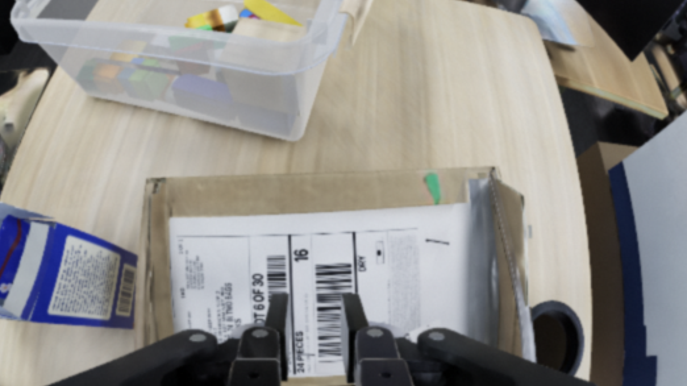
> How much should the claw move across and up or down to aim at the point at 404,120? Tell me briefly.
You'd go 9.5 cm to the right and 11.0 cm up.
> Give the along-axis distance from the fingertip plane to the point at 585,283. Tell me briefly.
13.1 cm more.
> what's the in-plane offset to the point at 374,99 from the tool tip's line
Tell me briefly.
About 6.6 cm to the right and 13.4 cm up.
> How far forward is the point at 374,99, measured from the fingertips along where the gripper points? Tell me briefly.
22.2 cm forward.
> Would the point at 404,120 remain out ahead of the end effector after it moves 50 cm forward?
No.
> Measure the sideways offset of the point at 585,283 from the jaws. Tell me briefly.
I'd say 28.2 cm to the right.
